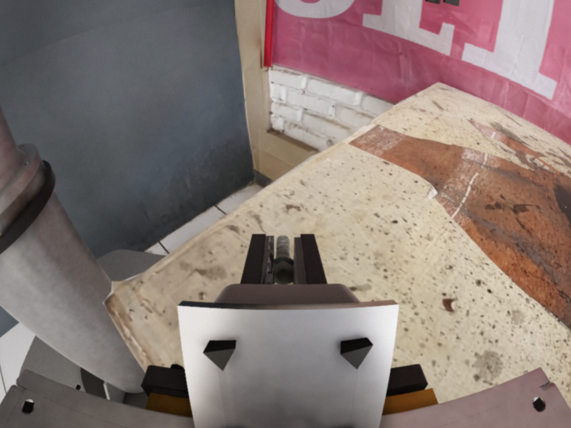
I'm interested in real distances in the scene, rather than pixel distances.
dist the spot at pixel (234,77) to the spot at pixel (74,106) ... 0.63 meters
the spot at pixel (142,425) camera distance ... 0.04 meters
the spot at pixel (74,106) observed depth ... 0.60 meters
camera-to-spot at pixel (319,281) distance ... 0.10 meters
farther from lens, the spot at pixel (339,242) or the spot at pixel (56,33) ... The spot at pixel (56,33)
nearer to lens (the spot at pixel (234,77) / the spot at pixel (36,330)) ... The spot at pixel (36,330)
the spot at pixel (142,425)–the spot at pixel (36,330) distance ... 0.29 meters
